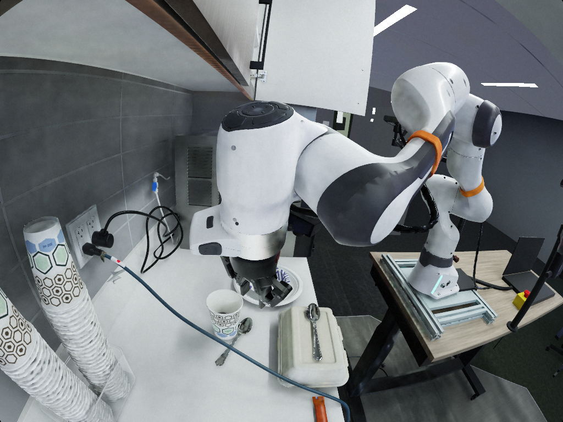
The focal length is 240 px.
Of the spot at pixel (x=398, y=98) and the paper cup at (x=231, y=300), the one in front from the camera's view is the spot at pixel (x=398, y=98).
Seen from the camera, the spot at pixel (x=150, y=222) lies at a depth of 80.7 cm.
Between the laptop at (x=528, y=258) and the spot at pixel (x=299, y=145), the greater distance from the camera belongs to the laptop at (x=528, y=258).
Along the camera's viewing axis, the tan takeout container at (x=314, y=376) is 42.2 cm out.
The distance between the lens and the spot at pixel (x=166, y=368) is 43.2 cm.
Between the spot at pixel (x=386, y=270) and the spot at pixel (x=106, y=232), the one that lies farther from the camera is the spot at pixel (x=386, y=270).
The scene depth at the spot at pixel (x=213, y=360) is 48.3 cm.
